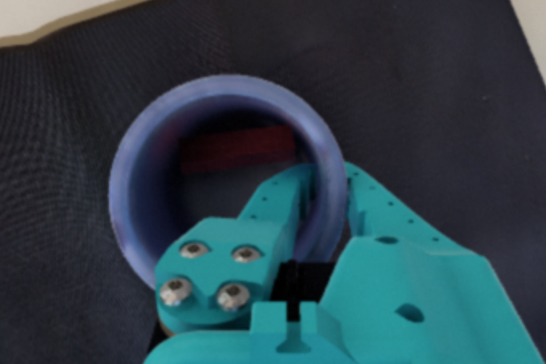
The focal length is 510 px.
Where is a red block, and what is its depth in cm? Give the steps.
Pixel: (197, 154)
Opposite edges: (179, 156), (294, 142)
Span in the image = √((294 - 179)² + (156 - 142)²) = 116 px
Real span ≈ 4.4 cm
Depth = focal length × real span / span in the image = 510 × 4.4 / 116 = 19.3 cm
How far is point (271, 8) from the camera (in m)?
0.233
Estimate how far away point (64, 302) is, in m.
0.222
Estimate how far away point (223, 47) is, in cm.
23.2
